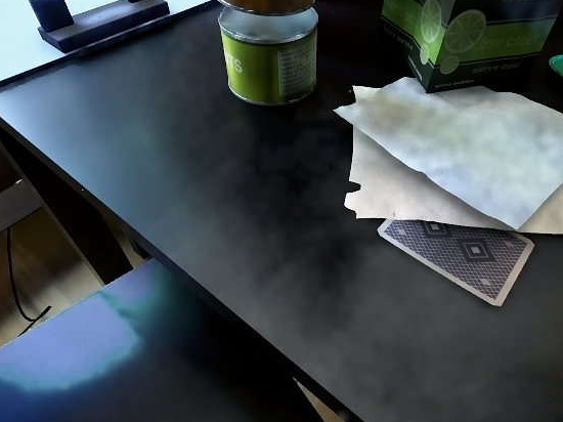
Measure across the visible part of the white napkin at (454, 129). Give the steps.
Physical size: about 16.6 cm
Edge pixels: (377, 90), (562, 183)
Size in pixels = sqrt((562 - 377)^2 + (183 - 90)^2) = 207 px
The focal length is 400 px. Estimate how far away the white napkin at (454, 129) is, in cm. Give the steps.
Distance from the camera = focal length * physical size / size in pixels = 400 * 16.6 / 207 = 32.1 cm
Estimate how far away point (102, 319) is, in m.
0.538
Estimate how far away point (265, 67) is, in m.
0.336
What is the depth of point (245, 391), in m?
0.482
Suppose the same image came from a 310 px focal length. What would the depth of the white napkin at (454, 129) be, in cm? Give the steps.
Distance from the camera = focal length * physical size / size in pixels = 310 * 16.6 / 207 = 24.9 cm
